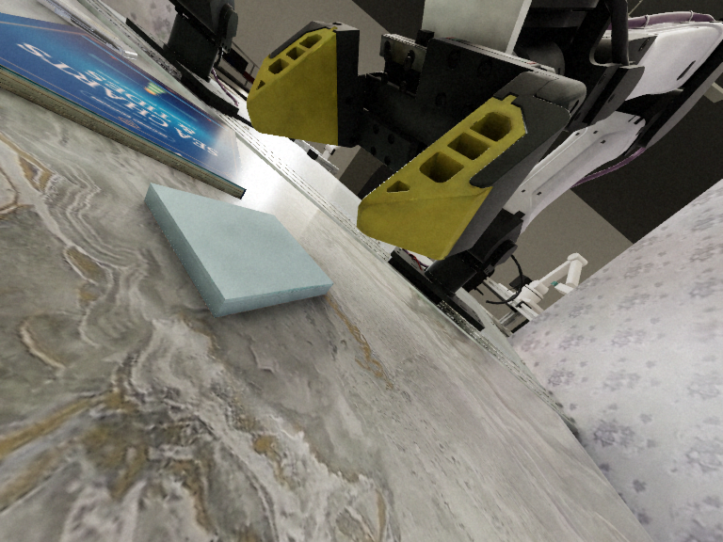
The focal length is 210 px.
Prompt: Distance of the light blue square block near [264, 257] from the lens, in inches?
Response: 4.6

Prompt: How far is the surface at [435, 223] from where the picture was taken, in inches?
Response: 2.9

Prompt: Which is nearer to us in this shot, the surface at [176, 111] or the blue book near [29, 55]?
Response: blue book near [29, 55]

